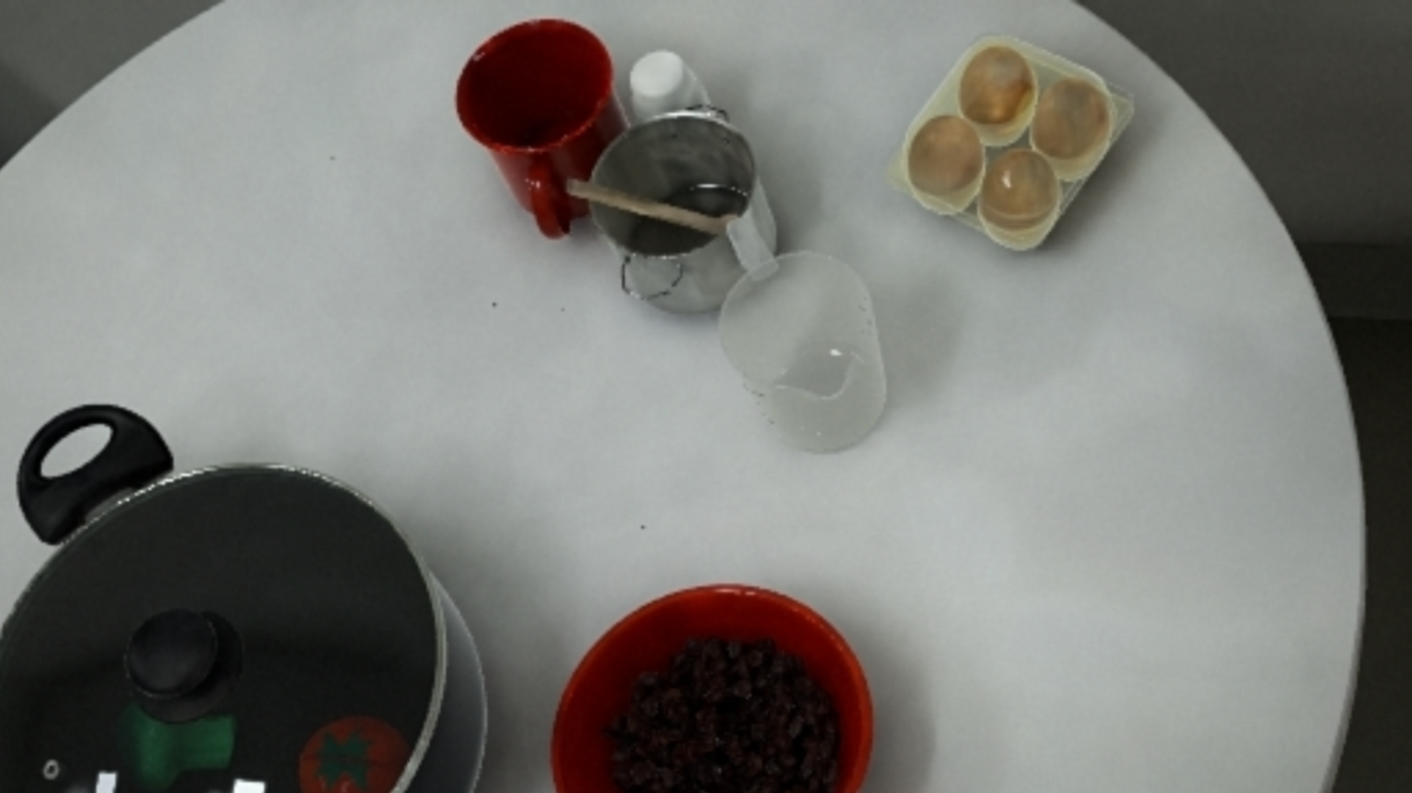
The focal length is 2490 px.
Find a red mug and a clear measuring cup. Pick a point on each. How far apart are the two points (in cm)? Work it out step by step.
Red mug: pixel (560, 97), depth ≈ 146.3 cm
Clear measuring cup: pixel (829, 362), depth ≈ 136.2 cm
Difference in the image plane ≈ 22.4 cm
Depth difference = 146.3 - 136.2 = 10.1 cm
Straight-line distance = √(difference in the image plane² + depth difference²) = √(22.4² + 10.1²) = 24.6 cm
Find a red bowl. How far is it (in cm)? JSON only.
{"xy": [582, 783], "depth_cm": 124.2}
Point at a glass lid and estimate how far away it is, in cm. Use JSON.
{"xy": [125, 742], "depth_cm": 120.6}
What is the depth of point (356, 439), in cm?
141.1
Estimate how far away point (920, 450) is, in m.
1.327
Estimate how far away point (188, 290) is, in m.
1.484
